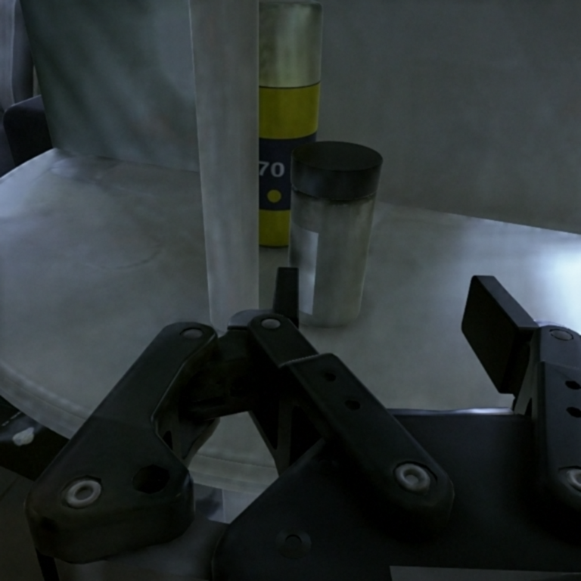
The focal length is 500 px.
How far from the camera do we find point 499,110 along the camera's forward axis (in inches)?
14.19

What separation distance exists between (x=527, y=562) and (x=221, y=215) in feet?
0.629

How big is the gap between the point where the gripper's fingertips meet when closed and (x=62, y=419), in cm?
15.5

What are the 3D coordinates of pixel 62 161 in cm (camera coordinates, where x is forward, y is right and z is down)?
(47.6, -21.8, -12.3)

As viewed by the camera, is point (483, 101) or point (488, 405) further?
point (483, 101)

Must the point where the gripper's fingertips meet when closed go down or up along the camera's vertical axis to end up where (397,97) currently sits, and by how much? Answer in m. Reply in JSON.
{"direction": "up", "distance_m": 0.147}

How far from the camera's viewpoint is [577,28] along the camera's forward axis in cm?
32.2

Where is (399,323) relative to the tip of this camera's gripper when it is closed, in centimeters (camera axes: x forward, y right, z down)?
(11.4, 3.2, 1.9)

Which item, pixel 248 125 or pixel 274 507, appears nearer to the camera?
pixel 274 507

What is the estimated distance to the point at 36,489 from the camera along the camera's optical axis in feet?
0.246

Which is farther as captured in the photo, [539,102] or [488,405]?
[539,102]

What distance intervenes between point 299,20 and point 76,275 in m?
0.202

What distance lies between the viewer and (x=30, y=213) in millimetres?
384

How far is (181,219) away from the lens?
385 millimetres

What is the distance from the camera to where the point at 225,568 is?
0.225 ft

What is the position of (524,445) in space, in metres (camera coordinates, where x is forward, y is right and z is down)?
(0.092, 0.043, 0.029)

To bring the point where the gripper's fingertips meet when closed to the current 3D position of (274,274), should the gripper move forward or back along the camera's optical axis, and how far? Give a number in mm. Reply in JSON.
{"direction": "forward", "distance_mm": 152}

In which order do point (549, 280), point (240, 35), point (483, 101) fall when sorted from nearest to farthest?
1. point (240, 35)
2. point (549, 280)
3. point (483, 101)

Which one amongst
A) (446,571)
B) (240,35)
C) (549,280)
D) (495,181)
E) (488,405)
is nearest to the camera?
(446,571)

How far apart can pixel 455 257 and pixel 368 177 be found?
0.147m

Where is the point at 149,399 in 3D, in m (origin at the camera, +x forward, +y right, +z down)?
(0.095, -0.027, 0.021)

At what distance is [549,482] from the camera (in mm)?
75

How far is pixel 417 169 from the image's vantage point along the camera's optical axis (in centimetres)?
40.1

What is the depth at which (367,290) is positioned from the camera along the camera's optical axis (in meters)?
0.313

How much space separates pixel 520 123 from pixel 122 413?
364mm

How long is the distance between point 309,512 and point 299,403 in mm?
24

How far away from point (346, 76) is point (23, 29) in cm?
78.0
